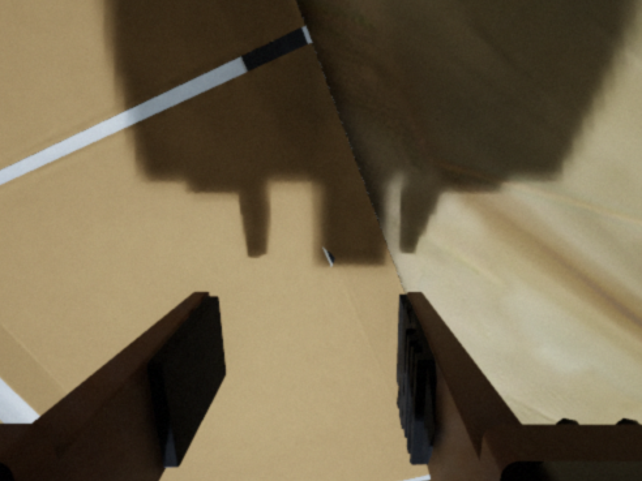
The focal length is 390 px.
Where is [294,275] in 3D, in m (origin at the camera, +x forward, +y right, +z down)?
(0.157, -0.010, 0.015)

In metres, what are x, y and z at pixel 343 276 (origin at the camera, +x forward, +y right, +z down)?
(0.155, 0.010, 0.015)

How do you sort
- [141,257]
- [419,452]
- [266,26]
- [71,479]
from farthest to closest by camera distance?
[141,257] → [266,26] → [419,452] → [71,479]

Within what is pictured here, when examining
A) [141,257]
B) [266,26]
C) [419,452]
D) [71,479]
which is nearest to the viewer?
[71,479]

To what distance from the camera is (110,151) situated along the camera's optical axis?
0.142 m

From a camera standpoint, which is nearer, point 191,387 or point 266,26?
point 191,387

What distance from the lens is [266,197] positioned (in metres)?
0.144

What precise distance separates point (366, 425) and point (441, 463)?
5.20 inches

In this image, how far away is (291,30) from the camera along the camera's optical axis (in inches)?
4.83

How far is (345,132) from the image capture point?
0.439 feet

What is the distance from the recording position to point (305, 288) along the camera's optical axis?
15.9cm

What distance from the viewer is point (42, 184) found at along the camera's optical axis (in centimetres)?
14.9

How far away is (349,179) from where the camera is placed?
139 mm

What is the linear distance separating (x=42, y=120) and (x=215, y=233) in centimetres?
6.7

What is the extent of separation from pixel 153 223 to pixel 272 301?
0.179ft

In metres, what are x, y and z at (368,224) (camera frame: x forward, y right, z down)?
(0.146, 0.018, -0.005)

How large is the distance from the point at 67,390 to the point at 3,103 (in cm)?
13.0

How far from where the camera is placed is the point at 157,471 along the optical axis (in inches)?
3.07

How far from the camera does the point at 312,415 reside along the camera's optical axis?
0.615ft

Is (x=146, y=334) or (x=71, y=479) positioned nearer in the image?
(x=71, y=479)

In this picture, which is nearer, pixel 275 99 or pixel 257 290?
pixel 275 99

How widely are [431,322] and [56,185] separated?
0.463 ft
